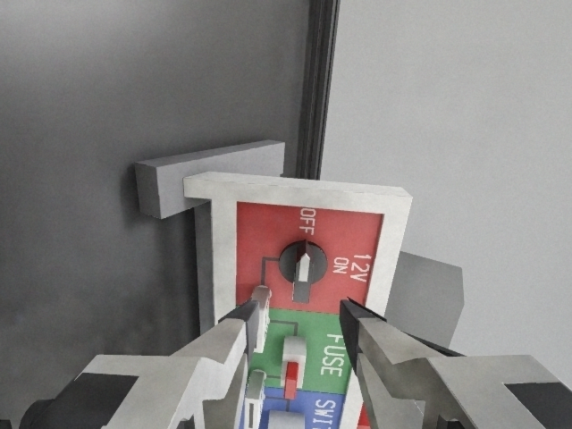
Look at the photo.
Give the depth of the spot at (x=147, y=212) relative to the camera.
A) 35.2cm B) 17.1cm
B
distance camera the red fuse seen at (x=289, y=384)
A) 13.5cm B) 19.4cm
B
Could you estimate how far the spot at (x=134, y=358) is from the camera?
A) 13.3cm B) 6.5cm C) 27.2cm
B
